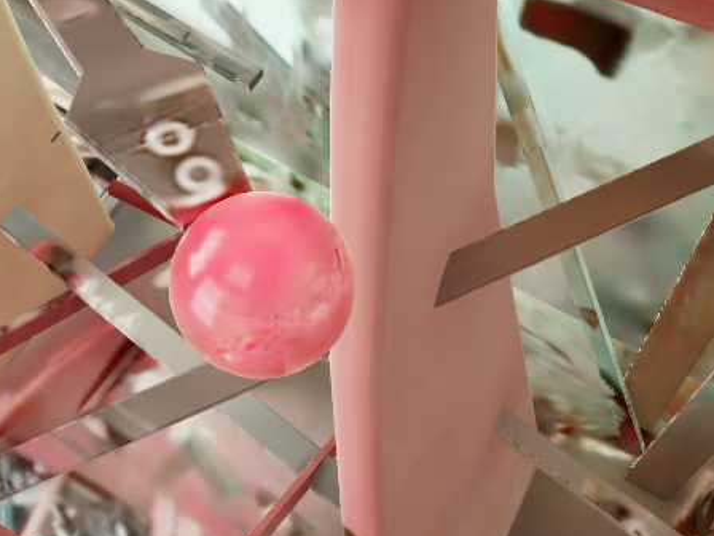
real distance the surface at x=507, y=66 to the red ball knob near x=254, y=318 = 60.8 cm
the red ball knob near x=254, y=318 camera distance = 17.0 cm
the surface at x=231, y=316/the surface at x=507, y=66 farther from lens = The surface at x=507, y=66
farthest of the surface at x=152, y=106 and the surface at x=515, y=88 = The surface at x=515, y=88
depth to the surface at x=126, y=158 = 19.8 cm
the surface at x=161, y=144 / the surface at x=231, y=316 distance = 5.4 cm
